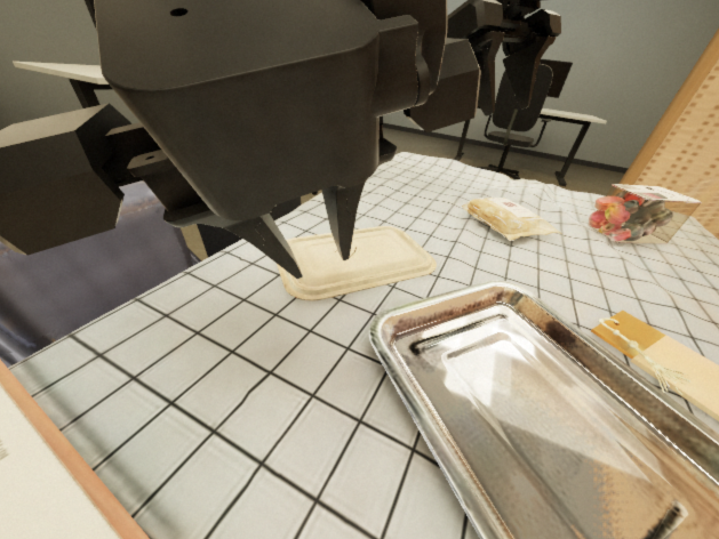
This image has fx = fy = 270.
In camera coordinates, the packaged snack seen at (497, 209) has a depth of 41.3 cm.
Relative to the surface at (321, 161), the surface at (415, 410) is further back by 9.8 cm.
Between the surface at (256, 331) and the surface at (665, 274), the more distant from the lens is the surface at (665, 274).
